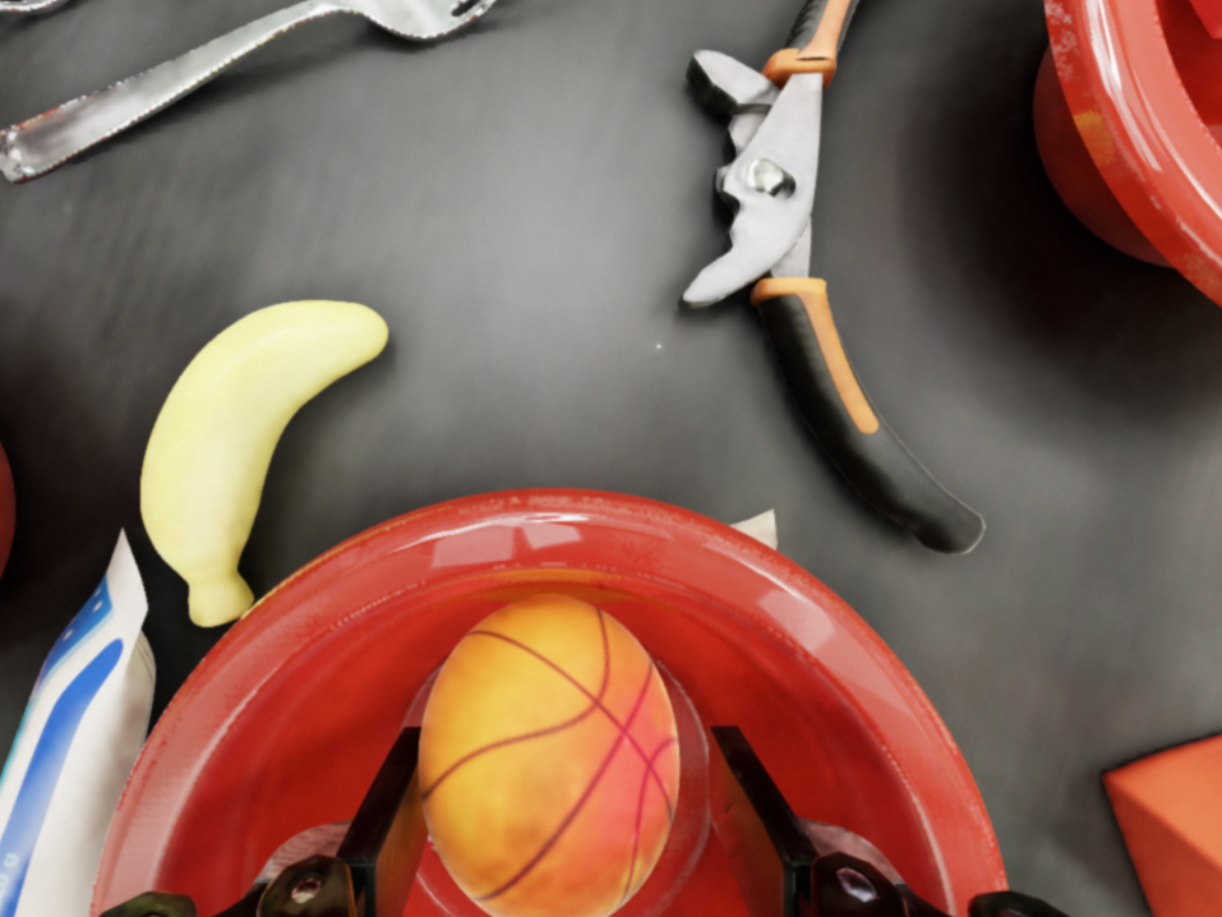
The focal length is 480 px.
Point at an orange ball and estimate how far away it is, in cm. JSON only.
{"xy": [580, 816], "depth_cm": 8.1}
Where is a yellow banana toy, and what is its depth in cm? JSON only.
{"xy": [208, 404], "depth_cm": 11.5}
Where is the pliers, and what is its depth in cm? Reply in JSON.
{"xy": [770, 238], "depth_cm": 13.4}
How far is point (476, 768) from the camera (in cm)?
8.5
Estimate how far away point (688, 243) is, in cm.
14.8
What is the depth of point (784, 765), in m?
0.12
